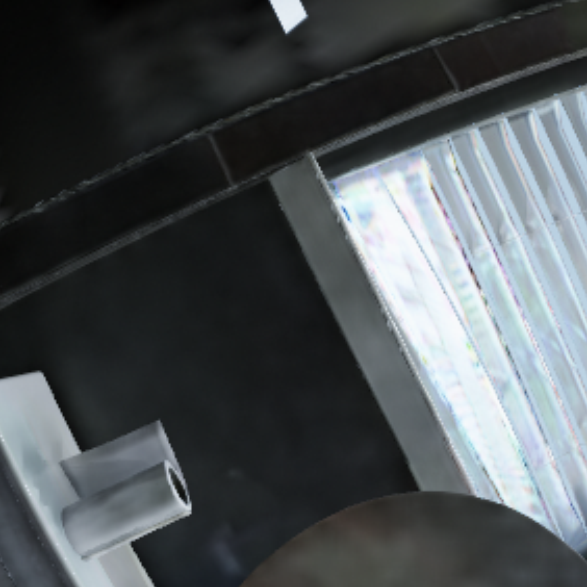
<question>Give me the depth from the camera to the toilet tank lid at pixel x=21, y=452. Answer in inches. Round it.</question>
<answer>23</answer>
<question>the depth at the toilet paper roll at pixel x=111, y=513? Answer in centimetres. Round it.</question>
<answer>59</answer>
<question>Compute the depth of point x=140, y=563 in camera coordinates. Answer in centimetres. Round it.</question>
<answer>77</answer>
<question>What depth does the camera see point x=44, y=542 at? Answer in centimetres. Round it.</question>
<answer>56</answer>
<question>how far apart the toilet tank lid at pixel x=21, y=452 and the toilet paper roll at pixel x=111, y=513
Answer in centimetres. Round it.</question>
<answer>10</answer>
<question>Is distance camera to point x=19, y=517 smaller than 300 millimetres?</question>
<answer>Nope</answer>
